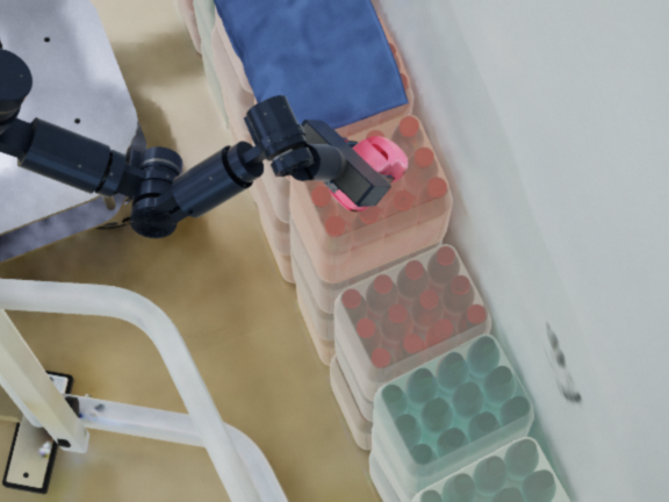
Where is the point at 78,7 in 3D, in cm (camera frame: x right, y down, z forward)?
(-52.8, -50.1, 366.5)

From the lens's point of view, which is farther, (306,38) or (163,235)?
(306,38)

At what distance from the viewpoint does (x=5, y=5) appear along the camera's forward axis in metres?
3.672

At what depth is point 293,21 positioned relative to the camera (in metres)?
3.079

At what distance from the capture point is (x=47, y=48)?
3637mm

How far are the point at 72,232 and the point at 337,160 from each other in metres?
1.056

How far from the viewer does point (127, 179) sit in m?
2.818

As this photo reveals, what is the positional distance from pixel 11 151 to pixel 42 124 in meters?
0.064

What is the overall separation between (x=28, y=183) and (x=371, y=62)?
85.8 centimetres

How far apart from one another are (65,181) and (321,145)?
0.406 m

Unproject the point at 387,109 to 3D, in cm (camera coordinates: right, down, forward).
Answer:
(9.0, -24.0, 302.8)

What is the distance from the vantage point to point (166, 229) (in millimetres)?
2813

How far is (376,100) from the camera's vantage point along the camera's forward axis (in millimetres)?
3026

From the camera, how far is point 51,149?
274.5 centimetres

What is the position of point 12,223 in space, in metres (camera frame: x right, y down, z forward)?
(-0.637, -0.054, 3.515)

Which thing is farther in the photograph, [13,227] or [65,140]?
[13,227]

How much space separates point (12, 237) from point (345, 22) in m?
0.971

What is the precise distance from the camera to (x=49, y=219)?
12.036 ft

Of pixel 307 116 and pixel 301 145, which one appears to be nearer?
pixel 301 145

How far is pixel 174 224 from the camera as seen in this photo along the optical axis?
2.807 m

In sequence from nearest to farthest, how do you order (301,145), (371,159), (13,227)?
(301,145), (371,159), (13,227)

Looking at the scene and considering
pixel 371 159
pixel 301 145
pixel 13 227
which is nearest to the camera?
pixel 301 145

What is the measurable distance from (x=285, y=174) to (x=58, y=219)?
3.626ft
